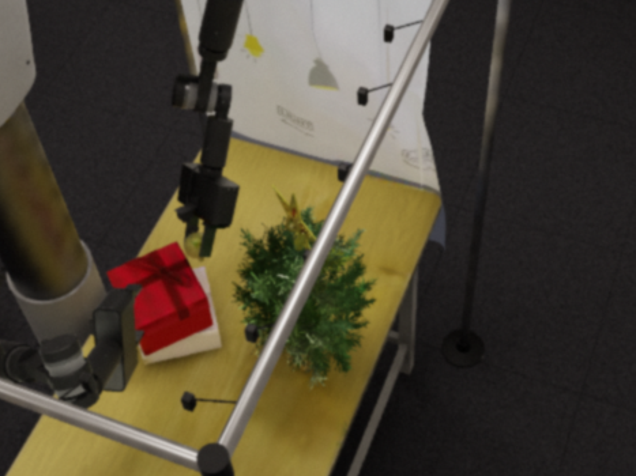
How far is the gold star ornament at (294, 216) from me, looking through this camera? Use feet. Format: JSON
Answer:
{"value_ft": 5.7}
How far is the red gift box at (154, 346) from me, looking through this camera? Use feet. Format: JSON
Answer:
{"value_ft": 6.7}
what is distance of the surface at (173, 27) to the camera
Use feet. Format: JSON
Answer:
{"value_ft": 12.5}
which is nearer, the surface at (503, 429) or the surface at (300, 407)
Format: JSON
Answer:
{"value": "surface at (300, 407)"}
